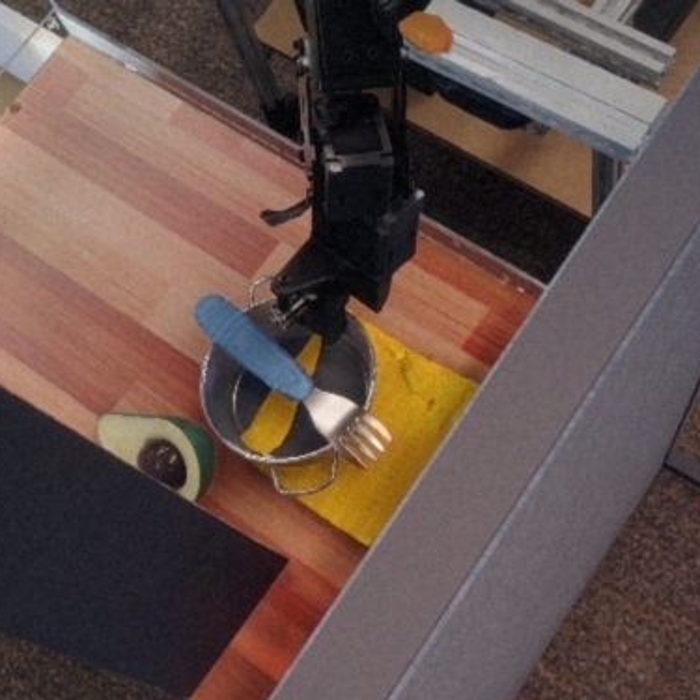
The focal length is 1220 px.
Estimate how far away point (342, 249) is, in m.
0.59
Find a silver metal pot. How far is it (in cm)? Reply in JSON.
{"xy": [223, 400], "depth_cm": 68.3}
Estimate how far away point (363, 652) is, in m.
0.39
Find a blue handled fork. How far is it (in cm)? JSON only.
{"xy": [271, 363], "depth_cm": 65.8}
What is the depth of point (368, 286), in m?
0.65
